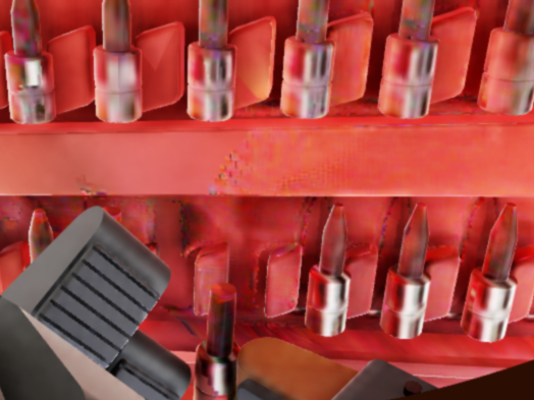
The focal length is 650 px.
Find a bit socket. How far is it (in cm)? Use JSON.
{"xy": [413, 304], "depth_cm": 17.4}
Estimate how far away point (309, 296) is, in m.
0.18
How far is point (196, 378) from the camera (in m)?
0.17
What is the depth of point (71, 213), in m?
0.20
